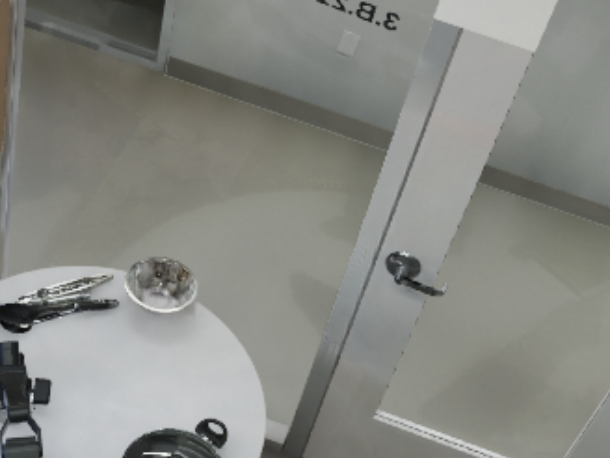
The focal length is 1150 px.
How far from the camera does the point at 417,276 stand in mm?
3114

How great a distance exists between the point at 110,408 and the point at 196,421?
0.722ft

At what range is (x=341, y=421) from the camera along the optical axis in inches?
141.67

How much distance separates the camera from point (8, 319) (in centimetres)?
297.6

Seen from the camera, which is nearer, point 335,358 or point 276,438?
point 335,358

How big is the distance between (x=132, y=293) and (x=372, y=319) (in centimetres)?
68.2

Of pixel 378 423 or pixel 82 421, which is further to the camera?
pixel 378 423

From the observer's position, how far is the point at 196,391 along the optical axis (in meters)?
2.981

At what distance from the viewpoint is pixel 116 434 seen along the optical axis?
2.834 metres

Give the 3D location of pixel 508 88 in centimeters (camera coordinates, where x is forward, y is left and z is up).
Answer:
(266.4, -46.5, 32.0)

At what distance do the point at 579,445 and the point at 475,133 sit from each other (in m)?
1.127

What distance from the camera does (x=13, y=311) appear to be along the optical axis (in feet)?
9.863

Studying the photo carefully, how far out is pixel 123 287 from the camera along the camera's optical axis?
3178 millimetres

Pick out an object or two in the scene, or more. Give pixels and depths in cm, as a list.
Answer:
- steel mixing bowl (144, 280): 318.0 cm

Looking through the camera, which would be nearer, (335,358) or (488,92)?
(488,92)

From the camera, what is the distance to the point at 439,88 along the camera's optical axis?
8.910 ft

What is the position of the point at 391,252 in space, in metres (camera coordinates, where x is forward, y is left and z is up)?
(3.082, -0.231, -0.062)

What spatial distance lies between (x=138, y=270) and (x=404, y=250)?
73.1 cm
